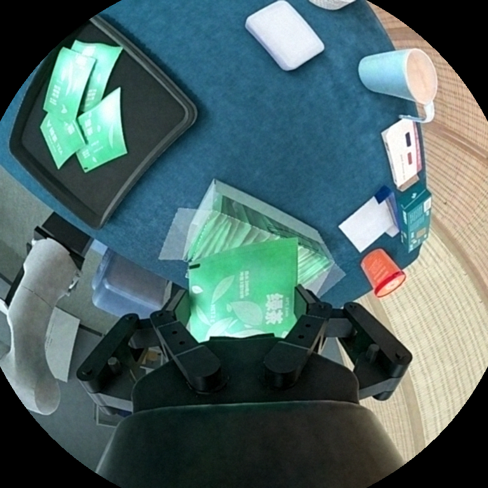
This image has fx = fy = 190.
(1) Does aligning the hand with the white rounded block at (x=293, y=47) involve moving right? Answer in JSON.
Solution: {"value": true}
(2) How far are the pincers' tips from the green packet at (x=107, y=131)? (in centimetres) Answer in JSON.
Solution: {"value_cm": 28.3}
(3) How far must the end effector travel sideways and vertically to aim directly at the black tray at (x=98, y=193)? (in centimetres) Answer in JSON. Use signs: + is right and down.
Solution: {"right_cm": -25.0, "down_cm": -11.4}
(4) Are my finger tips less than 54cm off from the white small carton at (x=401, y=153)? Answer in JSON.
Solution: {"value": true}
(5) How far is the black tray at (x=98, y=193) from me, looking through this camera? (in centimetres) Answer in JSON.
Solution: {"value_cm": 25.5}
